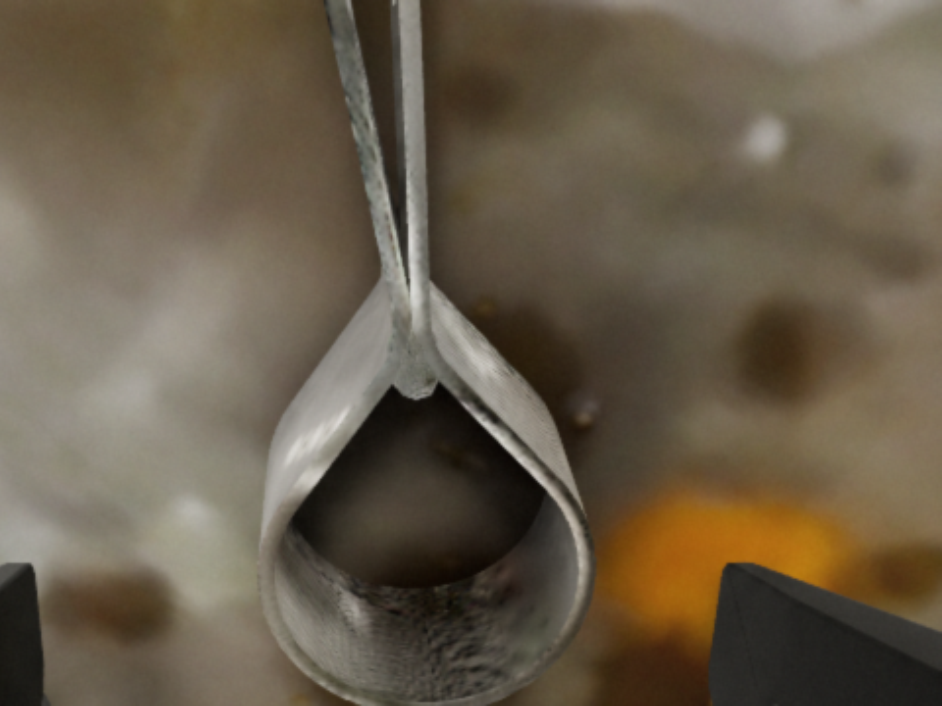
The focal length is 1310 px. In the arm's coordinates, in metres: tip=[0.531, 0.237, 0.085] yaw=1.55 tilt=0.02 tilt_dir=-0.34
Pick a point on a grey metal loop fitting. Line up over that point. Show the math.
Grey metal loop fitting: pixel (515, 612)
Spot straight below the gripper: (365, 434)
Gap right in the picture ≈ 0.018 m
Gap up in the picture ≈ -0.018 m
Picture right, in the arm's axes = (cos(yaw), sin(yaw)) = (cos(1.55), sin(1.55)) = (0.021, 1.000)
Picture up, in the arm's axes = (-sin(yaw), cos(yaw)) = (-1.000, 0.021)
Move = gap right · picture right + gap up · picture up = 0.018 · (0.021, 1.000) + (-0.018) · (-1.000, 0.021) = (0.018, 0.018) m
Target = tip + move = (0.531, 0.237) + (0.018, 0.018) = (0.549, 0.255) m
Length of the move = √(0.018² + 0.018²) = 0.025 m
Already lined up (within 0.02 m)? 0.025 ≥ 0.02, so no
